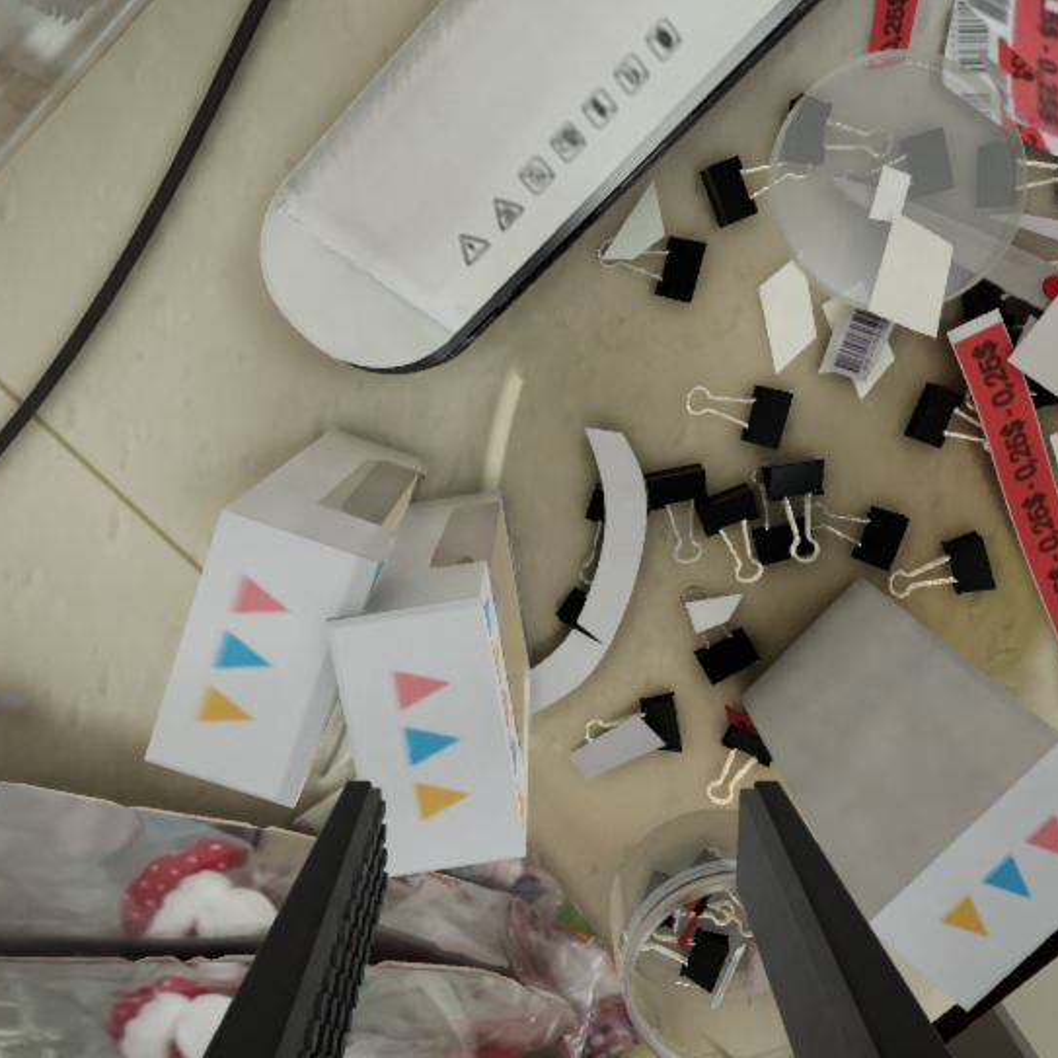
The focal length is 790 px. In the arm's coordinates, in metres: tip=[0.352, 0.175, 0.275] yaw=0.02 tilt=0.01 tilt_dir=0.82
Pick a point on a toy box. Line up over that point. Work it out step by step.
Toy box: at (466, 737)
Spot straight below the gripper: (545, 526)
Error right in the image ≈ -0.024 m
Error up in the image ≈ -0.023 m
Image right, in the arm's axes = (cos(yaw), sin(yaw)) = (cos(0.02), sin(0.02)) = (1.000, 0.020)
Image up, in the arm's axes = (-sin(yaw), cos(yaw)) = (-0.020, 1.000)
Move = error right * image right + error up * image up = -0.024 * (1.000, 0.020) + (-0.023) * (-0.020, 1.000) = (-0.024, -0.023) m
Goal = tip + move = (0.352, 0.175) + (-0.024, -0.023) = (0.328, 0.152) m
Length of the move = sqrt((-0.024)^2 + (-0.023)^2) = 0.033 m
Lined up to begin with (within 0.02 m)? 0.033 >= 0.02, so no
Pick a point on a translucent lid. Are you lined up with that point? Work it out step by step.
Translucent lid: at (961, 176)
Spot straight below the gripper: (545, 526)
Error right in the image ≈ 0.169 m
Error up in the image ≈ 0.150 m
Image right, in the arm's axes = (cos(yaw), sin(yaw)) = (cos(0.02), sin(0.02)) = (1.000, 0.020)
Image up, in the arm's axes = (-sin(yaw), cos(yaw)) = (-0.020, 1.000)
Move = error right * image right + error up * image up = 0.169 * (1.000, 0.020) + 0.150 * (-0.020, 1.000) = (0.166, 0.153) m
Goal = tip + move = (0.352, 0.175) + (0.166, 0.153) = (0.518, 0.328) m
Length of the move = sqrt(0.166^2 + 0.153^2) = 0.226 m
Lined up (within 0.02 m)? 0.226 >= 0.02, so no
